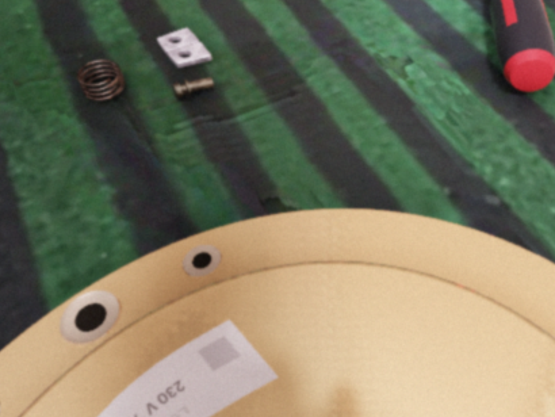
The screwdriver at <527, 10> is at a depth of 26.0 cm.
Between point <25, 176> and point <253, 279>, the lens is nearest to point <253, 279>.
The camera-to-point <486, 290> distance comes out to 14.8 cm.
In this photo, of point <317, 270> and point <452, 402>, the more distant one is point <317, 270>.
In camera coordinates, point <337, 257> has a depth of 16.0 cm.
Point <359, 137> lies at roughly 26.2 cm from the camera.
